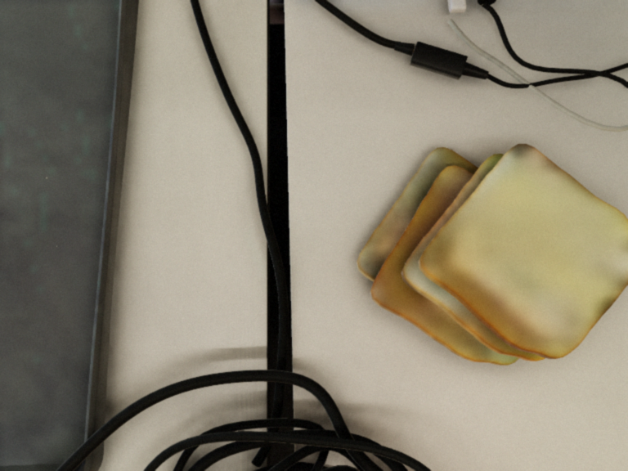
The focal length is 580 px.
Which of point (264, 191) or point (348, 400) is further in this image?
point (264, 191)

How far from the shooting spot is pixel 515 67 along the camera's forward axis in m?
0.44

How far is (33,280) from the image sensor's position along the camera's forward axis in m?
0.40

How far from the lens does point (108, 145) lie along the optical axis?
42.7 cm

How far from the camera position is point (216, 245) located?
0.41 m

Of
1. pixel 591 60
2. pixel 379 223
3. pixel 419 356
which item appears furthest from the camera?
pixel 591 60

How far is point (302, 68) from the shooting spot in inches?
17.12

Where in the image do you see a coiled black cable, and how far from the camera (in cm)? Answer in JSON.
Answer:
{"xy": [166, 452], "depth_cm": 34.3}

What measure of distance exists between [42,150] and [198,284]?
0.15 meters

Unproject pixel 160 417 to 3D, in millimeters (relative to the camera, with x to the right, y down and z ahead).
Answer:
(-99, 118, 378)

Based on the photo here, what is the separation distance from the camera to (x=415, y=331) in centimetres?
38.2

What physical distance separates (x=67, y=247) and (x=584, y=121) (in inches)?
14.85

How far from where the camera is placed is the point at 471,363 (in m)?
0.38

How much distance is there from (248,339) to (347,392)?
7.5cm

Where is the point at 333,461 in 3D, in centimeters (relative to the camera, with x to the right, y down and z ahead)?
(1.2, 13.9, 36.0)

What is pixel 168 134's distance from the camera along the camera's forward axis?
17.04 inches

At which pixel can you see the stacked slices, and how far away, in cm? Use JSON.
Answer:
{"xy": [523, 257], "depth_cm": 34.7}

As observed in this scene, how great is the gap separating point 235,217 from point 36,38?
0.704 feet

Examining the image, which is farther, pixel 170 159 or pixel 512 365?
pixel 170 159
